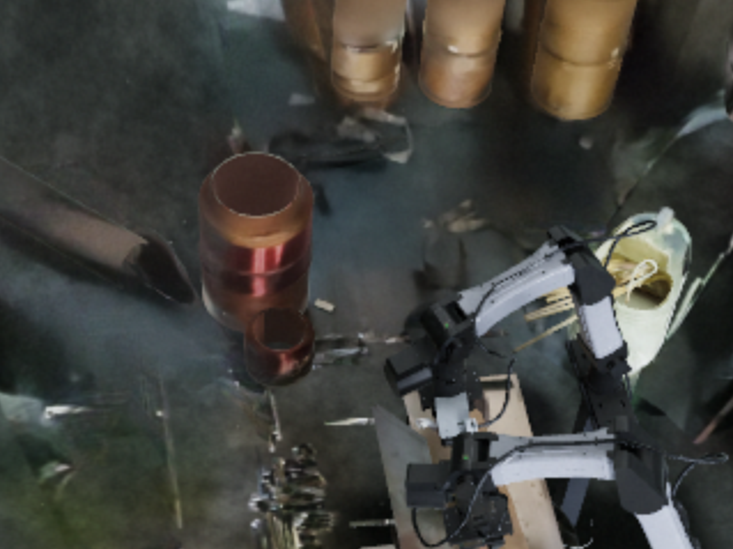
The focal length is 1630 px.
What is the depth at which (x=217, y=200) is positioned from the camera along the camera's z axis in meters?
3.30

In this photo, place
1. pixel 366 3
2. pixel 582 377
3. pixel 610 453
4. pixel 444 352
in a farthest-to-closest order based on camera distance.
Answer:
pixel 366 3
pixel 582 377
pixel 444 352
pixel 610 453

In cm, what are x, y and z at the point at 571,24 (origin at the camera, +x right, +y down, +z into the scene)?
(47.4, -57.9, 380.4)

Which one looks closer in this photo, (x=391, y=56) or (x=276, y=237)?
(x=276, y=237)

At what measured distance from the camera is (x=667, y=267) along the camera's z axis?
10.774 ft

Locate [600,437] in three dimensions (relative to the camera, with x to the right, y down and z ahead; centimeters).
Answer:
(33.3, 23.2, 230.1)

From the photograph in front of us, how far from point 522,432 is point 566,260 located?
44.8 cm

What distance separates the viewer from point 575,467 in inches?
90.71

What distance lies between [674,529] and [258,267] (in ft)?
4.04

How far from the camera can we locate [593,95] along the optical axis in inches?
155.75

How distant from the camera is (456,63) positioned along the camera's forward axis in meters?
3.90

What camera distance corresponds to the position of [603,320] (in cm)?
268.1

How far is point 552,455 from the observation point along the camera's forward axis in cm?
230.2

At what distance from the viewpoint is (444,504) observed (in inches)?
94.59

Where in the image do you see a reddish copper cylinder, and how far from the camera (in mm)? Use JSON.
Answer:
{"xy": [265, 265], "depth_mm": 3344}

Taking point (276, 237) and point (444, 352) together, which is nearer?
point (444, 352)

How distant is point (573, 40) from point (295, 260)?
93.1 cm

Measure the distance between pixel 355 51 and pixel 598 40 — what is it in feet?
1.88

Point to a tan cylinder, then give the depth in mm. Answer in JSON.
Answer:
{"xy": [458, 14], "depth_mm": 3790}
